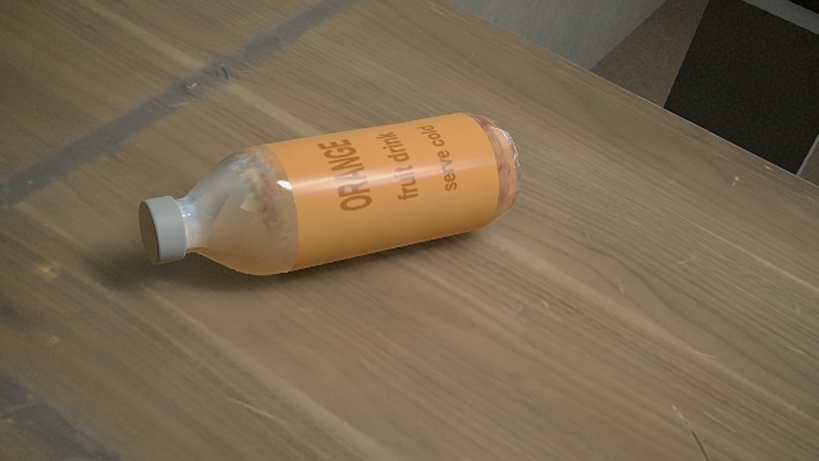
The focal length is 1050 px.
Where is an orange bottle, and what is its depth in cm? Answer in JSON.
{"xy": [373, 182], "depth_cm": 55.0}
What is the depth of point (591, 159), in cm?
70.9
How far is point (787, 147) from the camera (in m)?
0.98
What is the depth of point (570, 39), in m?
2.23
